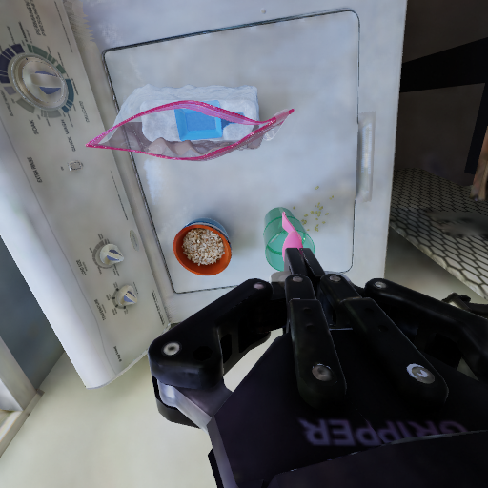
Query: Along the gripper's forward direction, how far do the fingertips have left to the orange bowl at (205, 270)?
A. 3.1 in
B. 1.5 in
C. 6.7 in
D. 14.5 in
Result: D
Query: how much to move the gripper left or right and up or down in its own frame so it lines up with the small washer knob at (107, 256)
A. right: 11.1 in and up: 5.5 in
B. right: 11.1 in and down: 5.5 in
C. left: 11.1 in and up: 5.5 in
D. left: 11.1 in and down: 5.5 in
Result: D
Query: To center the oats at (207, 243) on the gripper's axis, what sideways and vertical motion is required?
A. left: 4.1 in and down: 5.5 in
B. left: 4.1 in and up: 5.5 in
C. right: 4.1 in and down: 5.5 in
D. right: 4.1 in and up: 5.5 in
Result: A
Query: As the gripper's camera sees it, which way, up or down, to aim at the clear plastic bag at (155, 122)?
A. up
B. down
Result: A
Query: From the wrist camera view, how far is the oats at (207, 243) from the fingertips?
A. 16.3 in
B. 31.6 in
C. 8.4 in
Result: A
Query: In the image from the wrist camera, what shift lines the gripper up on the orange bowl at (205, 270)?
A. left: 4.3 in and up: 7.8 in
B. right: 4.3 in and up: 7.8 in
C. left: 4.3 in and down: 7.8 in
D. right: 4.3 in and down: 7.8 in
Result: C
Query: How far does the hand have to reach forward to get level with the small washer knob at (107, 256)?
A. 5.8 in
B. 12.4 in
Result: B
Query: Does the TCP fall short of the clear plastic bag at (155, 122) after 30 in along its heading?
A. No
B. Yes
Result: A
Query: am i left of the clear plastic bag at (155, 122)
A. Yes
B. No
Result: B
